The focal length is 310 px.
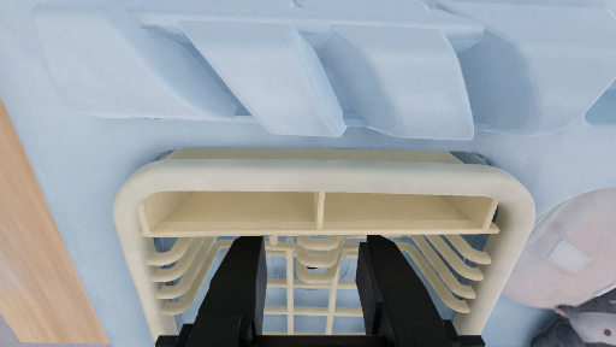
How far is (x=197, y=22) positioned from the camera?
0.211ft

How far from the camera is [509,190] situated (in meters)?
0.088

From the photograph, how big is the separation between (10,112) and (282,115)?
0.082m

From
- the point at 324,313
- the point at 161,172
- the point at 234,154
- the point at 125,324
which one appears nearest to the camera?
the point at 161,172

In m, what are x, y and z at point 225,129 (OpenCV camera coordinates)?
(-0.024, -0.013, 0.089)

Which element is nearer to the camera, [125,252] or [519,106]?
[519,106]

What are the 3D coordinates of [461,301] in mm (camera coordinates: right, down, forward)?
(59, 49, 118)

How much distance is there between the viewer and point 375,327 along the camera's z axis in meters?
0.102

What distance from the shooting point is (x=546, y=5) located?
7.4 centimetres

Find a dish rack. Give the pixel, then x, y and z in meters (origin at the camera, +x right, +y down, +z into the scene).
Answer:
[224, 198], at (-0.033, 0.010, 0.122)

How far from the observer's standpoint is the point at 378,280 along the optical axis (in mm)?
103

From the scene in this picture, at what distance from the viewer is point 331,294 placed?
0.618 feet

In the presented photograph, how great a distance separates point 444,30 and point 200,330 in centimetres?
9.8

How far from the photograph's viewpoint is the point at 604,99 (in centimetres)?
11.1

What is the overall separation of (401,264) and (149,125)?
0.310ft

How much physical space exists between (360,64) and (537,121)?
4.2 centimetres

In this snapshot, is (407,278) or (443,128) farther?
(407,278)

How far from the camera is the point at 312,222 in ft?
0.334
